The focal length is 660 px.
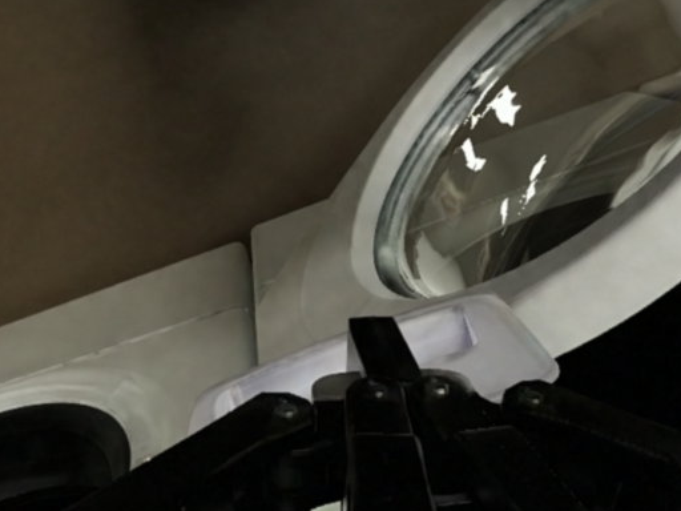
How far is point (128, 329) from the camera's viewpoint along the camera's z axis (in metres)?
0.808

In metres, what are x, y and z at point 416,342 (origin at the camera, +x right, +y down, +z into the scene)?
(0.032, 0.036, 0.275)

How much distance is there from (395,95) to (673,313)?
536mm

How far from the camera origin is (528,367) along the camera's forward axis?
213 mm

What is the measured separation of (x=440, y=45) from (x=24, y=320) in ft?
2.663

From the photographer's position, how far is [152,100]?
38.72 inches

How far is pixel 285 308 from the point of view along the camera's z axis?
54.4 centimetres

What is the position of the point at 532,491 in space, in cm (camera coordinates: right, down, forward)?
(2.9, 3.4, 9.0)

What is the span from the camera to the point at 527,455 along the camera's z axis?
0.099m

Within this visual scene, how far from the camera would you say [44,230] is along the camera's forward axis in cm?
101.8

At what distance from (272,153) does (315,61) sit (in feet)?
0.531

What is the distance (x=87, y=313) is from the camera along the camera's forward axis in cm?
92.0

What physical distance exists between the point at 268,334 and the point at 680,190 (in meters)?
0.367

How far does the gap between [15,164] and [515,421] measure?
3.404ft

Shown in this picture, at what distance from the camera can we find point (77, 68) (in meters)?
0.949

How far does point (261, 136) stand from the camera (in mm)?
1027

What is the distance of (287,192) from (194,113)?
0.639 ft

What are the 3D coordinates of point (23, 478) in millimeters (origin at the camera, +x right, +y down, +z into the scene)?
(-404, 292, 753)
